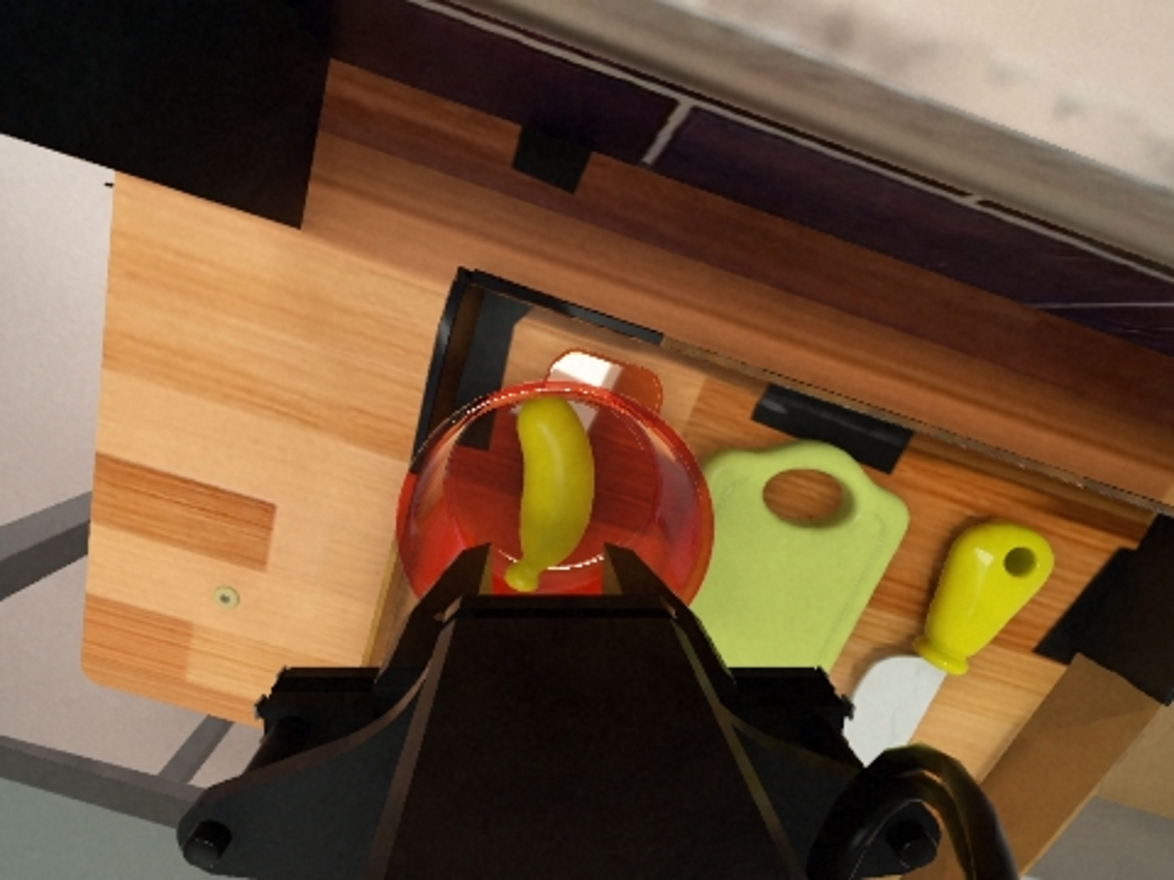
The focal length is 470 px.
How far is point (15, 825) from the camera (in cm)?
21.5
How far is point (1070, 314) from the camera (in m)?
0.150
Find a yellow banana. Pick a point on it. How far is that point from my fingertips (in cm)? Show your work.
Where the fingertips would meet: at (547, 586), depth ≈ 12.9 cm
Yellow banana: at (568, 504), depth ≈ 15.0 cm
Ahead = object depth - fingertip depth = 15.0 - 12.9 = 2.1 cm
Right of the fingertips ≈ 0.7 cm
Down from the fingertips ≈ -1.9 cm
Total distance = √(ahead² + right² + down²) = √(2.1² + 0.7² + (-1.9)²) = 2.9 cm
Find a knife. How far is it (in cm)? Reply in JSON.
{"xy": [1001, 585], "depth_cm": 16.5}
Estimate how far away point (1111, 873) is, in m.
0.273
